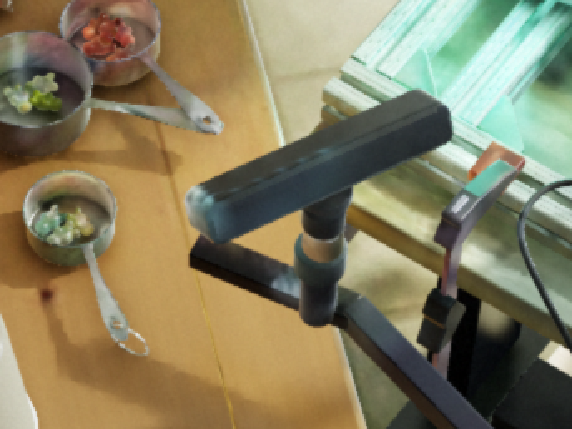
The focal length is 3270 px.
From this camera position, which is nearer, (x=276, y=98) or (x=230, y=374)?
(x=230, y=374)

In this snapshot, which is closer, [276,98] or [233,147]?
[233,147]

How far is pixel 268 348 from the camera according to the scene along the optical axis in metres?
2.200

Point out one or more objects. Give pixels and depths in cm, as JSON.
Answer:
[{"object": "large measuring cup", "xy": [50, 133], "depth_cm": 226.3}, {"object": "small measuring cup", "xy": [70, 182], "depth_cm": 225.3}]

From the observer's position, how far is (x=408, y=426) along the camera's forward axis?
119.42 inches

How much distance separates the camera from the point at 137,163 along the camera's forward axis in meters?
2.285

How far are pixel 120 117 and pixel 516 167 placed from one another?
290mm

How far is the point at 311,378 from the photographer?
2.187 m

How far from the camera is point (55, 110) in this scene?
2300 millimetres

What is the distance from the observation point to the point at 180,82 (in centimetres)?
232.7

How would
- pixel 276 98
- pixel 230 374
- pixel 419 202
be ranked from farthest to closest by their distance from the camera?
pixel 276 98 > pixel 419 202 > pixel 230 374

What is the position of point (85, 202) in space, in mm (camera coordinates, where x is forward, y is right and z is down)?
(2263, -139, -9)

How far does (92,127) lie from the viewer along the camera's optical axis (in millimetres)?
2302

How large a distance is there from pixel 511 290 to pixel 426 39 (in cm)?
21.1

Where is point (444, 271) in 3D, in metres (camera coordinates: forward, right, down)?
(2.361, 0.115, 0.041)

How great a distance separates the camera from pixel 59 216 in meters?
2.246

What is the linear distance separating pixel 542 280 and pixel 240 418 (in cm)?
30.4

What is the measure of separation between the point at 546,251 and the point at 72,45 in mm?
379
